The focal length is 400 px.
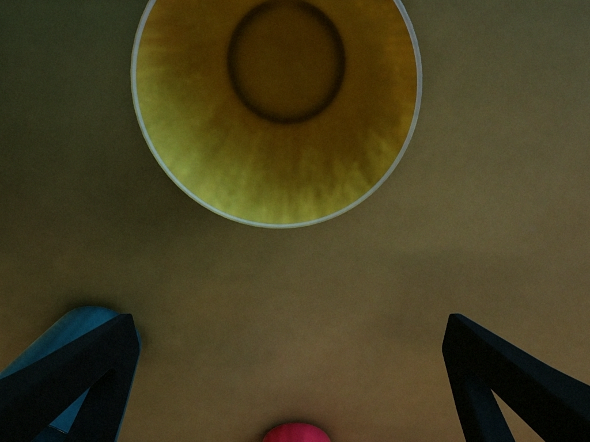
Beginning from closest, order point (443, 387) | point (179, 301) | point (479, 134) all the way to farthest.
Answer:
1. point (479, 134)
2. point (179, 301)
3. point (443, 387)

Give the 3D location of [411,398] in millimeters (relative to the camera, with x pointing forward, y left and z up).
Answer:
(288, -84, -129)

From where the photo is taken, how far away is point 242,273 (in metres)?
0.24

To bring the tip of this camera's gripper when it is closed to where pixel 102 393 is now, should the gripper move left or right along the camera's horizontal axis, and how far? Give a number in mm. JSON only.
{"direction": "left", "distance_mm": 47}

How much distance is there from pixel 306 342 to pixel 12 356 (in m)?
0.20

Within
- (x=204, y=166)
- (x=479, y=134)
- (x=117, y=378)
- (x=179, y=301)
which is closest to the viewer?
(x=117, y=378)

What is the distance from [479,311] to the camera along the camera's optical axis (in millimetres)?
250

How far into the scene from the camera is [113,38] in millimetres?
179

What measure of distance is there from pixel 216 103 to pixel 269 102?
1.33 inches

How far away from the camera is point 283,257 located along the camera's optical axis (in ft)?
0.76

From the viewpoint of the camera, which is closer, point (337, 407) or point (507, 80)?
point (507, 80)

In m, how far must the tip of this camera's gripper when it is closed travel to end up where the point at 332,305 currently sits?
0.14

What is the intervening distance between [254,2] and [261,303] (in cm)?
16.5

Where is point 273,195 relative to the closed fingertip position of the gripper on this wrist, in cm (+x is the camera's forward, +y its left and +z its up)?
(2.7, 0.6, 4.0)

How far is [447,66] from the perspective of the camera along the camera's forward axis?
183mm

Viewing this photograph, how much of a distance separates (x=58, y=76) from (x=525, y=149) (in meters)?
0.23

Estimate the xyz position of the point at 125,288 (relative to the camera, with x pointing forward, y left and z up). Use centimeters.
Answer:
(24.5, 10.4, -4.2)

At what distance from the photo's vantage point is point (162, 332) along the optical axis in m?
0.26

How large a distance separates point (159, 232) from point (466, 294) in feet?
0.61

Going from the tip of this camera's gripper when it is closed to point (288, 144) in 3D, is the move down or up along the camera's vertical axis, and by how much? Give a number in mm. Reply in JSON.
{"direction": "up", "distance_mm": 65}

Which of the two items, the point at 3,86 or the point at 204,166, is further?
the point at 3,86

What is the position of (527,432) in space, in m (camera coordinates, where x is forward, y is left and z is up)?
(0.305, -0.178, -0.162)

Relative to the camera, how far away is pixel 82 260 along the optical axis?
23.5 centimetres

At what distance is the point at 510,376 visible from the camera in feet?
0.27

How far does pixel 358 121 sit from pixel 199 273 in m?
0.14

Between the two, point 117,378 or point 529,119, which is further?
point 529,119

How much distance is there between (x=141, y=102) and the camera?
0.369 feet
